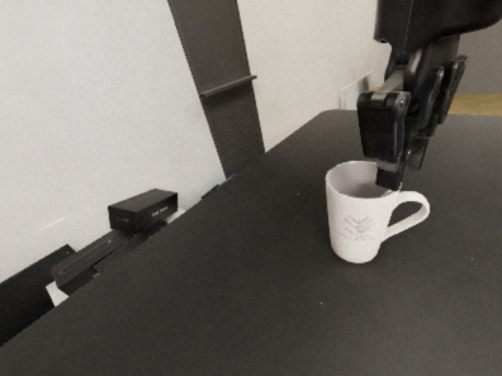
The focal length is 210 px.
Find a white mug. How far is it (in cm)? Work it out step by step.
Location: (349, 186)
Edges: (335, 165), (389, 236)
Span in pixels = √((389 − 335)² + (236 − 165)²) = 89 px
True span ≈ 12.5 cm
Depth = focal length × true span / span in pixels = 210 × 12.5 / 89 = 29.5 cm
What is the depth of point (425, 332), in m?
0.230
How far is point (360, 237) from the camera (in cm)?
26.8
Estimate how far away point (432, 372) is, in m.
0.204
